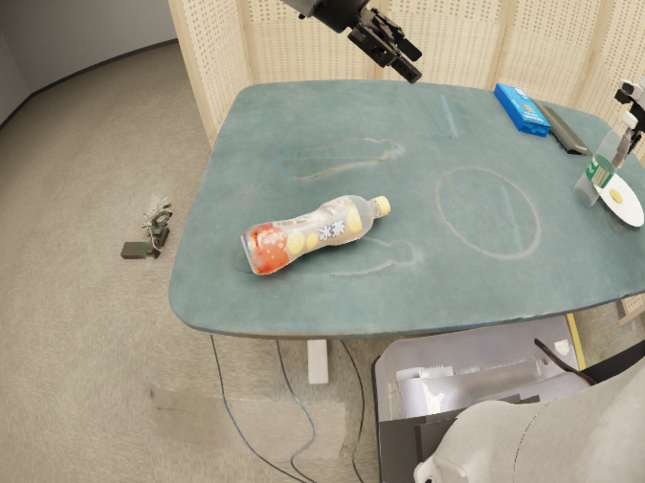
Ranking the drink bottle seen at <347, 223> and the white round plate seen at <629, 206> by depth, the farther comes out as the white round plate.
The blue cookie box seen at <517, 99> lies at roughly 670mm from the camera.
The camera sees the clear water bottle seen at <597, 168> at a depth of 428mm.
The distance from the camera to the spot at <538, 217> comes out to 476mm.
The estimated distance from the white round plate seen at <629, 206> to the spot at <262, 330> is 919mm.
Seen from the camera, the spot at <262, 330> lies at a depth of 373mm.
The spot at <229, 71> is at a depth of 833mm.
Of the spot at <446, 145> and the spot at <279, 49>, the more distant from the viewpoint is the spot at <279, 49>.
